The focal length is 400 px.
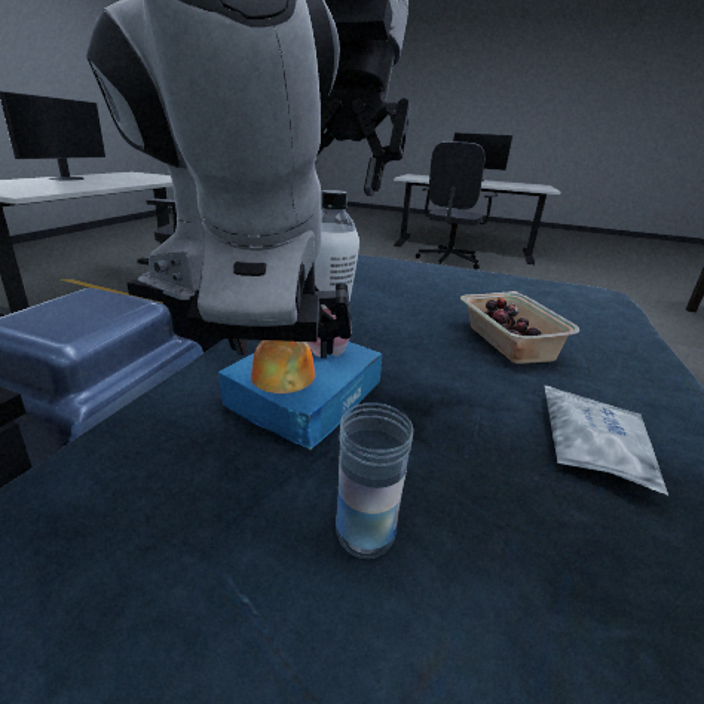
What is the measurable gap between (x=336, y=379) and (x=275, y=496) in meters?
0.146

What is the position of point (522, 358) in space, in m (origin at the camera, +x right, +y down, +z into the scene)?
(0.266, 0.005, 0.638)

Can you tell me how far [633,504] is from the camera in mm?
418

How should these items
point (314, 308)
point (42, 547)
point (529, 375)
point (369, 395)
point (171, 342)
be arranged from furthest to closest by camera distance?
point (171, 342) > point (529, 375) > point (369, 395) > point (42, 547) > point (314, 308)

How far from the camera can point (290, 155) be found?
215mm

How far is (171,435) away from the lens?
0.454 m

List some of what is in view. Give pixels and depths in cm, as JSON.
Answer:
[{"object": "clear jar", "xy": [389, 429], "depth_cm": 34.2}, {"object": "orange jelly", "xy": [274, 369], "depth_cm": 44.0}, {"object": "white packet", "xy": [574, 429], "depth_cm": 47.0}]

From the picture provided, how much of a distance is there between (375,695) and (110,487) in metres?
0.281

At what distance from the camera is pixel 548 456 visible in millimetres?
469

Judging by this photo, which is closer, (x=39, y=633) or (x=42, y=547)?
(x=39, y=633)

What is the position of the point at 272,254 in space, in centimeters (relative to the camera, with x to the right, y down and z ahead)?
(-5.4, -6.7, 26.3)

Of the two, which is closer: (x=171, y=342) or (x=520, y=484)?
(x=520, y=484)

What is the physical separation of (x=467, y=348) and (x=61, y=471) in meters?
0.572

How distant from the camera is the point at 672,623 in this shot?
12.76 inches

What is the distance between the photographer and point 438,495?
1.345 feet

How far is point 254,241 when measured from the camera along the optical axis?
257 millimetres

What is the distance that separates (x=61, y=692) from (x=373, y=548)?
0.693 ft

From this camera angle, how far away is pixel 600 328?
795 mm
